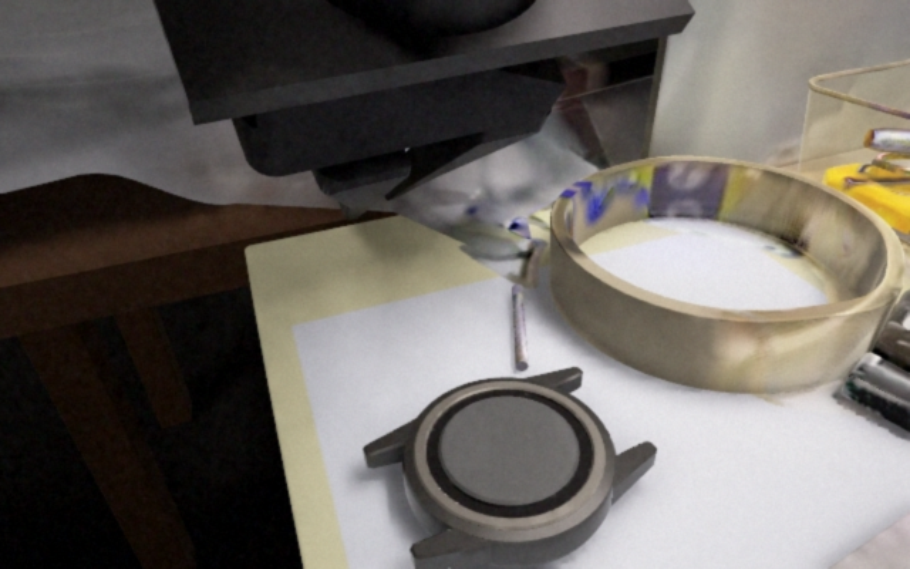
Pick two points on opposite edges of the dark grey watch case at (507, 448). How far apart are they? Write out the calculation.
Physical span ≈ 4.0 cm
Endpoints: (476, 381), (559, 558)
Span in the image = √((559 − 476)² + (558 − 381)²) = 195 px
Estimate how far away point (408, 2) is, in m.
0.11
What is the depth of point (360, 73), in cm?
11.0
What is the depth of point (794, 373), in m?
0.14
